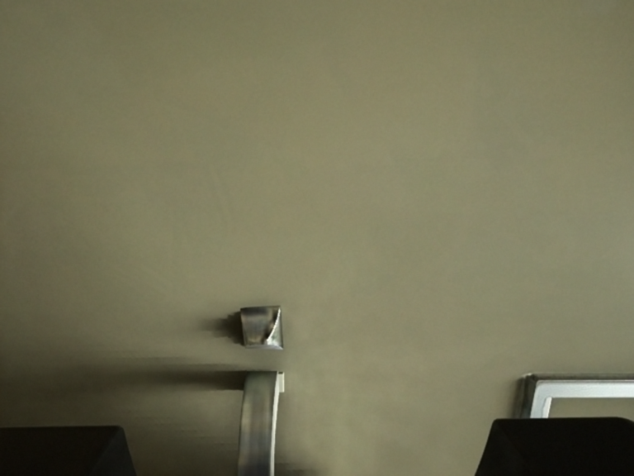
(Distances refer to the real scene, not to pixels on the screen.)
Euclidean distance the point at <292, 186> to the point at <145, 111>	5 cm
the point at <421, 405>–the point at <553, 318> distance	5 cm
camera-nearest of the point at <145, 111> and the point at <421, 405>	the point at <145, 111>
straight-line distance the point at <124, 199> to the point at <300, 332>	7 cm
distance camera to the point at <553, 318>	13 cm
depth to the point at <131, 158>	11 cm
the point at <300, 332> distance from viewpoint	13 cm
